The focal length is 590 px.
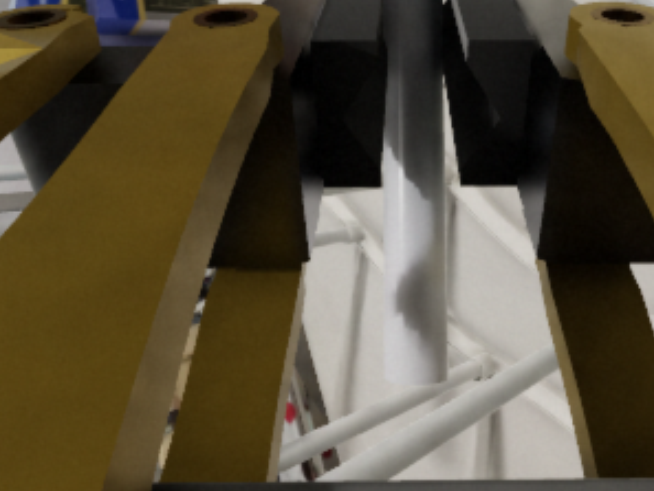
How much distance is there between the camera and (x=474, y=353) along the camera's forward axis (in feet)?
1.38

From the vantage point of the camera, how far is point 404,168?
0.345 feet

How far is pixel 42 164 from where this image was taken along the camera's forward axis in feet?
0.20

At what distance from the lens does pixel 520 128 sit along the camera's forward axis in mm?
69

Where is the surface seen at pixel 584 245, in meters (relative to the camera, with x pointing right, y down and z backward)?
(0.028, 0.000, -0.061)

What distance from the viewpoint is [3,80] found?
0.05 metres

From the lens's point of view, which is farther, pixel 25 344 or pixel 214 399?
pixel 214 399

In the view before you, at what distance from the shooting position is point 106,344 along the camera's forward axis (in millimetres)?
24

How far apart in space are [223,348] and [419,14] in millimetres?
74

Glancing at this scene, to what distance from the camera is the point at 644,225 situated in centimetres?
5.9

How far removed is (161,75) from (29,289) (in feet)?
0.07

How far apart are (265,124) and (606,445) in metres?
0.04

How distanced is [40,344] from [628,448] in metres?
0.04

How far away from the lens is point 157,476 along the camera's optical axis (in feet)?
4.10

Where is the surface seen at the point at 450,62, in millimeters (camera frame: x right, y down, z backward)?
(22, -32, -98)
